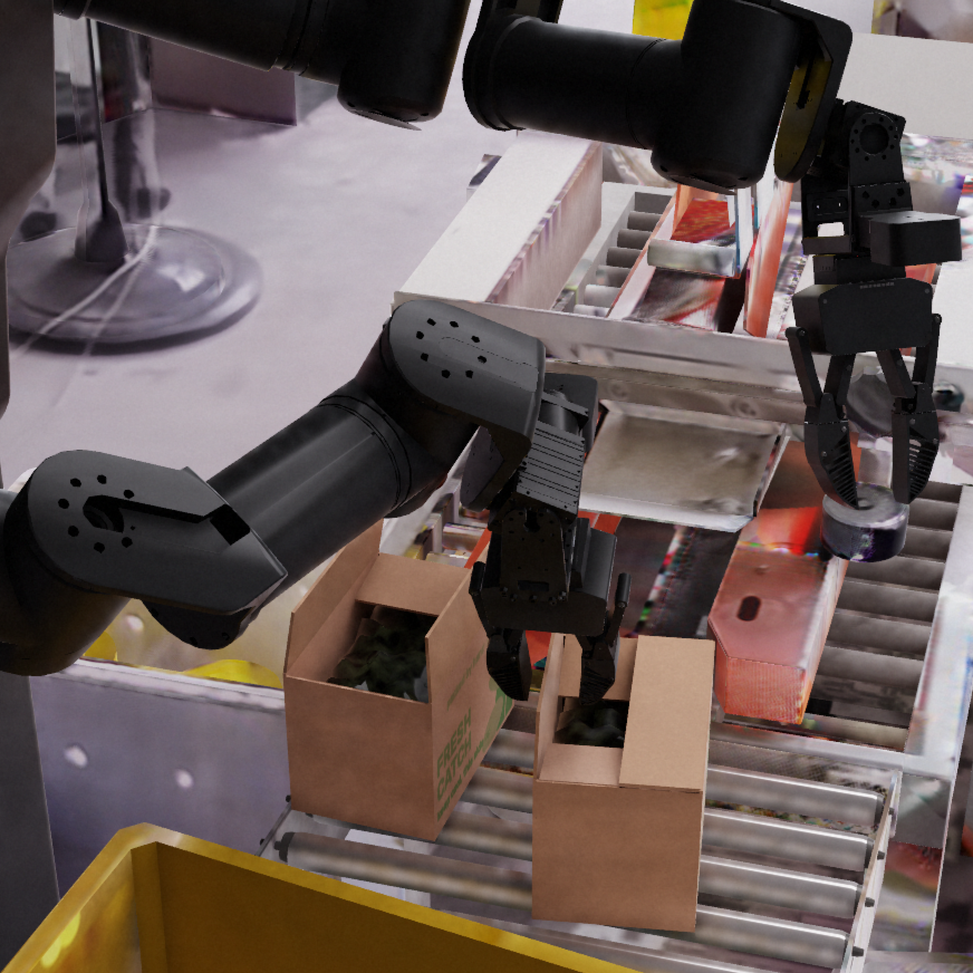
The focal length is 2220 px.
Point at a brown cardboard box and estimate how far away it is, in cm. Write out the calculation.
Position in the image: (609, 870)
Edge pixels: (610, 925), (628, 638)
Size in the image = sqrt((628 - 610)**2 + (925 - 638)**2) = 288 px
Actual size ~ 21.1 cm
Distance = focal length * actual size / size in the image = 2220 * 21.1 / 288 = 162.6 cm
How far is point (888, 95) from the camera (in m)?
2.90
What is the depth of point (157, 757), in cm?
223.7
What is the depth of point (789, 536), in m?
1.83
